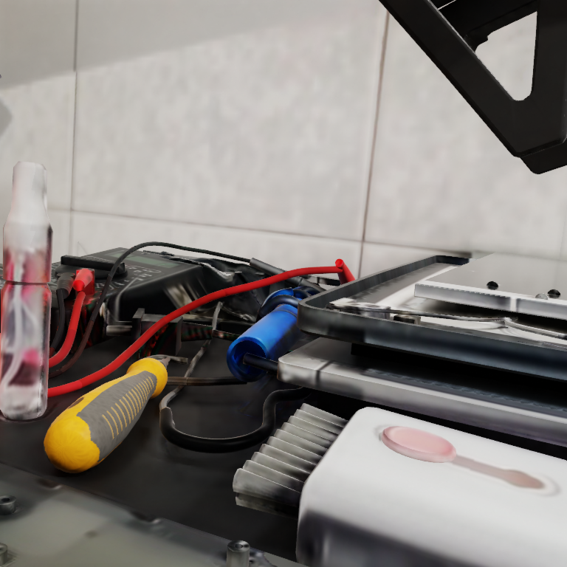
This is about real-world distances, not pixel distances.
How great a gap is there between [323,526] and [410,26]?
140 millimetres

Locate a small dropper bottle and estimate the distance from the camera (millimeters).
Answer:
(18, 308), 199 millimeters

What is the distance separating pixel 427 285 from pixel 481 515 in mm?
95

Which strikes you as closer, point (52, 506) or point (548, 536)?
point (548, 536)

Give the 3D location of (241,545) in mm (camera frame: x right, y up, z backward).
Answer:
(-9, -53, -126)

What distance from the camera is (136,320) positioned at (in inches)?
11.31

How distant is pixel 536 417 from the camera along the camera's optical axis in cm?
14.9

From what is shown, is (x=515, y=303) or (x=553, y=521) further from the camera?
(x=515, y=303)

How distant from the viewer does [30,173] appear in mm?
197

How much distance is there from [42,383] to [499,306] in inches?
5.96

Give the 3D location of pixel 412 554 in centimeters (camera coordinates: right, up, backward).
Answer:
(2.5, -5.2, -12.0)

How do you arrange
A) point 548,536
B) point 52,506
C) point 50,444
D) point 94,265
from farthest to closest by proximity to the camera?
point 94,265, point 50,444, point 52,506, point 548,536

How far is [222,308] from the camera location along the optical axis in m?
0.373

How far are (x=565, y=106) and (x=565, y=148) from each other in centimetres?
4.8

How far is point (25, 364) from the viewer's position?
202 mm

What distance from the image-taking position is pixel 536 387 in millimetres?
168

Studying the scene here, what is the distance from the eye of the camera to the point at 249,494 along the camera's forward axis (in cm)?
13.7

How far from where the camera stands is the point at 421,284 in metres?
0.206
